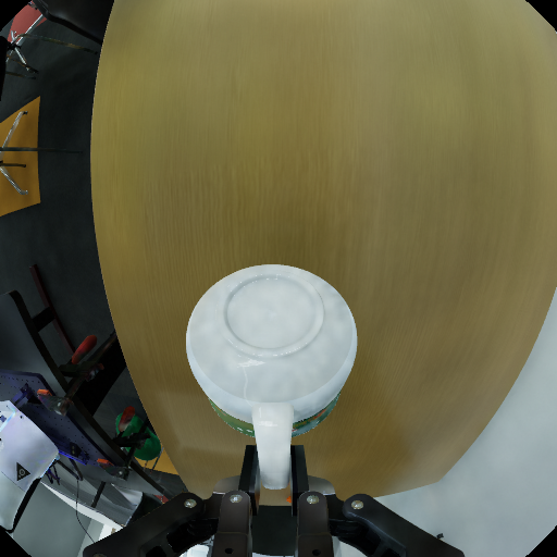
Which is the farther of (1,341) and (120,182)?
(1,341)

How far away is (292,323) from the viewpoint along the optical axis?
13.6cm

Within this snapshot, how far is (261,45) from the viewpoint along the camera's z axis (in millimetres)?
186

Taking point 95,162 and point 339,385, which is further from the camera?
point 95,162

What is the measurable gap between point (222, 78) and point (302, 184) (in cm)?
14.2

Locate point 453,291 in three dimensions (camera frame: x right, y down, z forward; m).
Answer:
(0.228, 0.016, 0.282)

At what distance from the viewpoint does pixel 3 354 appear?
28.9 cm

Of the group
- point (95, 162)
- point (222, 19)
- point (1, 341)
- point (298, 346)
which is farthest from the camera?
point (1, 341)

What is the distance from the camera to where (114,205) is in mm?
247

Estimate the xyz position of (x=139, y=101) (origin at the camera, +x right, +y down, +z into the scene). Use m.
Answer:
(-0.152, -0.194, 0.205)

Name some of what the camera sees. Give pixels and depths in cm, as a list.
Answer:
- white green cup (259, 361): 12.1 cm

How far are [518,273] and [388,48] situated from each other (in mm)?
359

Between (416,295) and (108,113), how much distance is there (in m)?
0.429

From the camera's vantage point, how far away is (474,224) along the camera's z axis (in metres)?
0.250

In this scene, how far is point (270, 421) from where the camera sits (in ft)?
0.361

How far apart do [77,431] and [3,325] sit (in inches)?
9.80

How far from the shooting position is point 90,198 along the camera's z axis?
3.007 feet

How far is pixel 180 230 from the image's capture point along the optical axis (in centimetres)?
25.9
